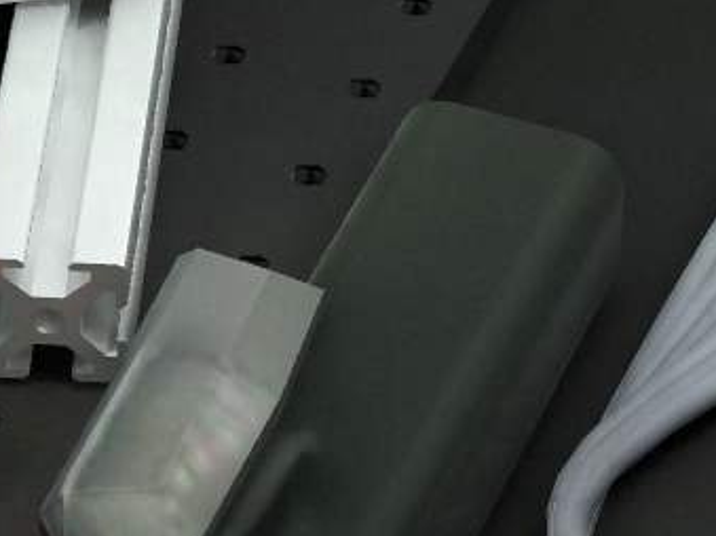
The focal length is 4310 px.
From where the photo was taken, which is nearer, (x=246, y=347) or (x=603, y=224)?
(x=246, y=347)

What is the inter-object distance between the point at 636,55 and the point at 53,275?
14.5cm

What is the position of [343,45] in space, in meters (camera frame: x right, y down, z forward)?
(-0.003, -0.039, 0.762)

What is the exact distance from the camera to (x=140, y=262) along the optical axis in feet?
2.30

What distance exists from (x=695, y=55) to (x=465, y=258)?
0.11m

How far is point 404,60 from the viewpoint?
0.76m

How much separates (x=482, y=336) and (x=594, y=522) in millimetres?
38

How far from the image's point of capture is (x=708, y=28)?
2.591ft

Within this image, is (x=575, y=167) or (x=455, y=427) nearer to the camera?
(x=455, y=427)

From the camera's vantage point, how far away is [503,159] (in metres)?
0.71

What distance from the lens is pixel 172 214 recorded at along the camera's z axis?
72.7 centimetres

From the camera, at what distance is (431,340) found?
2.207 feet

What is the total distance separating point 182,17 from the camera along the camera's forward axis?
2.517ft

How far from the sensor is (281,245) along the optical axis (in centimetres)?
72.1

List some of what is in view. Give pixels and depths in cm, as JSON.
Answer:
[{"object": "dark green rectangular block", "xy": [469, 245], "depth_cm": 69.0}]

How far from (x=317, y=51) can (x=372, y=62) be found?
0.01m

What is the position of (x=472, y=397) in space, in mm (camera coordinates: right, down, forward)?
(18, 20, 666)
